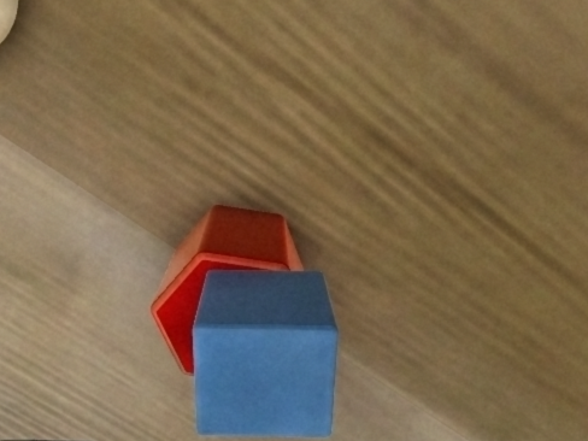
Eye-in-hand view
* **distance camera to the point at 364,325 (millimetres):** 180
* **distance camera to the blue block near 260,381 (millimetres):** 105
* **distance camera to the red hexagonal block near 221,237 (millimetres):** 136
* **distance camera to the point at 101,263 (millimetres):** 168
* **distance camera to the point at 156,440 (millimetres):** 195
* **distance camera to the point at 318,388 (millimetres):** 106
